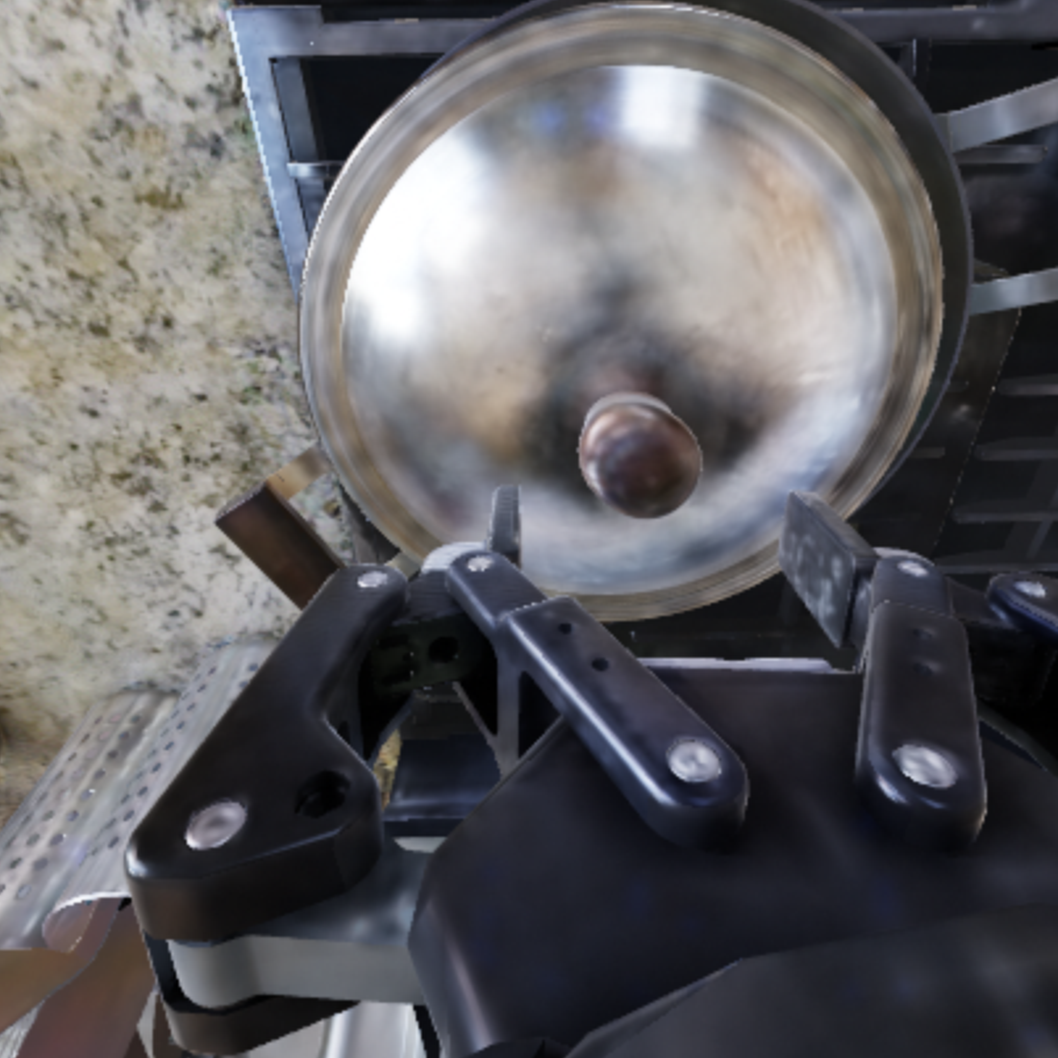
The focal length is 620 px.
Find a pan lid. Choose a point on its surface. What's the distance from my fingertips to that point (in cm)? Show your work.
Where the fingertips would meet: pixel (651, 511), depth ≈ 16.7 cm
Pan lid: pixel (617, 280), depth ≈ 21.0 cm
Forward = object depth − fingertip depth = 21.0 − 16.7 = 4.3 cm
Right of the fingertips ≈ -0.5 cm
Down from the fingertips ≈ -7.4 cm
Distance = √(forward² + right² + down²) = √(4.3² + (-0.5)² + (-7.4)²) = 8.6 cm
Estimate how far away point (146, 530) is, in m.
0.429
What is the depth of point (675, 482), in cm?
20.1
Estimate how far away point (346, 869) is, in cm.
6.4
